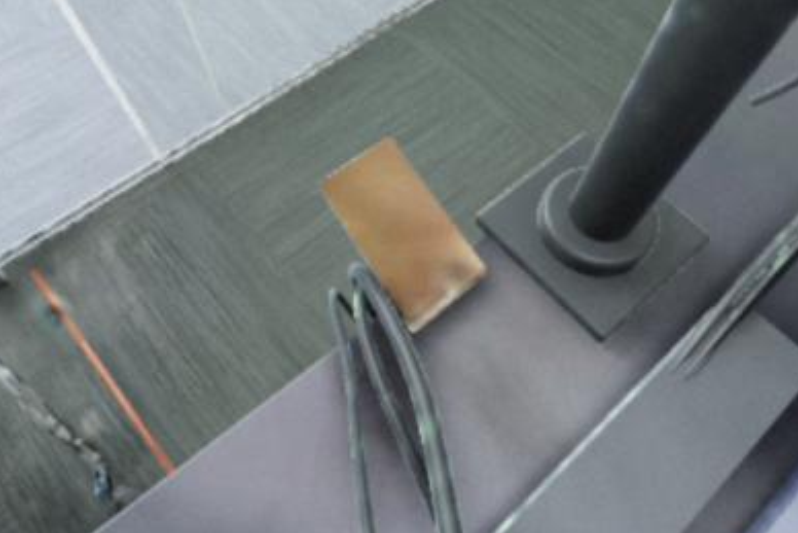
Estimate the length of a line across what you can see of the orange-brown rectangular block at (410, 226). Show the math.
Actual size ≈ 4.0 cm
Endpoints: (364, 259), (440, 205)
Apparent size = √((440 − 364)² + (259 − 205)²) = 93 px
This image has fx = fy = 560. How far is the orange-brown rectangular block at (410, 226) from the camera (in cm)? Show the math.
Distance from the camera = focal length × actual size ÷ apparent size = 560 × 4.0 ÷ 93 = 24.1 cm
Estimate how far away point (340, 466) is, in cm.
19.6
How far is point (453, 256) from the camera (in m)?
0.224
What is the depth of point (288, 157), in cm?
123.4
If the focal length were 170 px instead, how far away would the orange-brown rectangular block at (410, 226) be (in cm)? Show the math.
Distance from the camera = focal length × actual size ÷ apparent size = 170 × 4.0 ÷ 93 = 7.3 cm
